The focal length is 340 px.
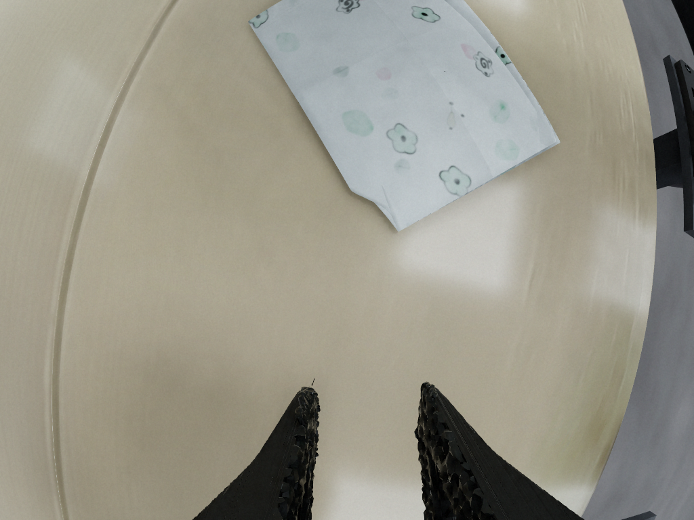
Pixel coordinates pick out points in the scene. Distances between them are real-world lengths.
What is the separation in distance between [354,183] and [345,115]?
0.128 feet

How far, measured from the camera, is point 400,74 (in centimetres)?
17.5

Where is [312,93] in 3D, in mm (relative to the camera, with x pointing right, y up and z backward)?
(-19, 94, -177)

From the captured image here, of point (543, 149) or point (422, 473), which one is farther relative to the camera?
point (543, 149)

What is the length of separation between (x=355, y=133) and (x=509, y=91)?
10.5 centimetres

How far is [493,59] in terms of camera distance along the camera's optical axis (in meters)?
0.180

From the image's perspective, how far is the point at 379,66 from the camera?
17.5 cm

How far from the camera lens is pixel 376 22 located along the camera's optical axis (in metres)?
0.173

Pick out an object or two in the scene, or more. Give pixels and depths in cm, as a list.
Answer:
- folded white patterned cloth [349, 68]: 17.6 cm

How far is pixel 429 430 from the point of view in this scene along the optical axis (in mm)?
82

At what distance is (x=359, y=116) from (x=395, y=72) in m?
0.035

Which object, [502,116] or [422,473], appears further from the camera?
[502,116]

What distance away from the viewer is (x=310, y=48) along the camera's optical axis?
179 mm

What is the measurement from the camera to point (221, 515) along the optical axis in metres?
0.043

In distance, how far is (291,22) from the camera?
180 millimetres

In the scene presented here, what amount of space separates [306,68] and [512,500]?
0.696 ft

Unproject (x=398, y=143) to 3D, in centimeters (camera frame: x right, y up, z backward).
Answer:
(2.8, 6.3, -17.7)
